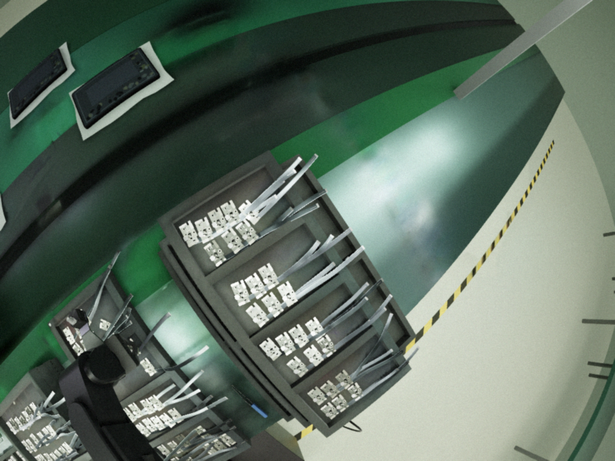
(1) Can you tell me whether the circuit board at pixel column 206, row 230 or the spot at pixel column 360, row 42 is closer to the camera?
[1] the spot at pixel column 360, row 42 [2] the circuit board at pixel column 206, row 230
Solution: [2]
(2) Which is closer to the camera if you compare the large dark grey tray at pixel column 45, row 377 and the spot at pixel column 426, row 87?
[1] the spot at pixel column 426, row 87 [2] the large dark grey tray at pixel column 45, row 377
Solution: [2]
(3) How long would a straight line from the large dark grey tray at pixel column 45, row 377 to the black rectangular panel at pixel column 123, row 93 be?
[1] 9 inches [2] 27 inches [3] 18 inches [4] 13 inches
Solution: [2]
